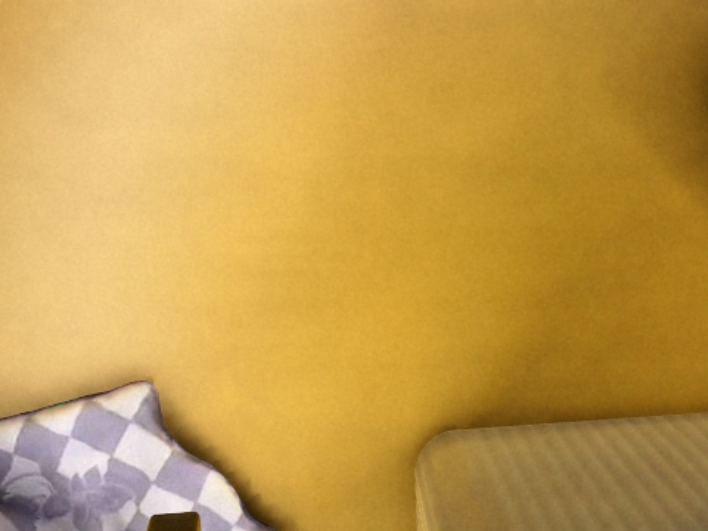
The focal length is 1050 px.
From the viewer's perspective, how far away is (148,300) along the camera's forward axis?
1.115 feet

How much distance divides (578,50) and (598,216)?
5.4 centimetres

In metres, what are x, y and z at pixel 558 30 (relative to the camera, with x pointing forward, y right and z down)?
(0.331, 0.064, -0.074)

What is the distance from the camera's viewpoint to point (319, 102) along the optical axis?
0.33m

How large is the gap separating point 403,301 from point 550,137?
0.233 feet

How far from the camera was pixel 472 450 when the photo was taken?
334 millimetres

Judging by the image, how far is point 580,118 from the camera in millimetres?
337

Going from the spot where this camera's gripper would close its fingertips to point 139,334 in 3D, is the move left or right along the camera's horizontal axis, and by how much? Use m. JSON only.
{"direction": "left", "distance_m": 0.091}

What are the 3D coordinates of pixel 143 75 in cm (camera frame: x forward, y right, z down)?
(32.4, -6.5, -5.9)

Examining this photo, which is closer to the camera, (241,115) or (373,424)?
(241,115)

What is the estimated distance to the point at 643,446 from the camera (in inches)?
13.01

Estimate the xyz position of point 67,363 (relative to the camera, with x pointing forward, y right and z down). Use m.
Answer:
(0.343, -0.094, 0.032)

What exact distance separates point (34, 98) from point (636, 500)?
0.21m

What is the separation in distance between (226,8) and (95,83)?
0.05 m

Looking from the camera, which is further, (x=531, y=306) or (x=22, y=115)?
(x=531, y=306)

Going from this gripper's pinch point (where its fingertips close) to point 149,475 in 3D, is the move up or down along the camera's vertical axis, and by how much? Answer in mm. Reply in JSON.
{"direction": "down", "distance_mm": 28}

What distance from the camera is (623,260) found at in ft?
1.14

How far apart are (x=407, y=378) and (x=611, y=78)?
117 mm

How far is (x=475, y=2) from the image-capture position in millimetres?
327

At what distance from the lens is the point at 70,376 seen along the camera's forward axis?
344 mm

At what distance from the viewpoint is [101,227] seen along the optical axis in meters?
0.33

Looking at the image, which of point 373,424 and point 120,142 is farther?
point 373,424

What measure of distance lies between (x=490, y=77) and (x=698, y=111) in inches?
2.70

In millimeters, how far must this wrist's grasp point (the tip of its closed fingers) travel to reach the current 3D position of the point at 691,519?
131

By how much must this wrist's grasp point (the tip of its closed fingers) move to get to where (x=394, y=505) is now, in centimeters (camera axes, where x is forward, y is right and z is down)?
(19.4, -0.6, 4.3)
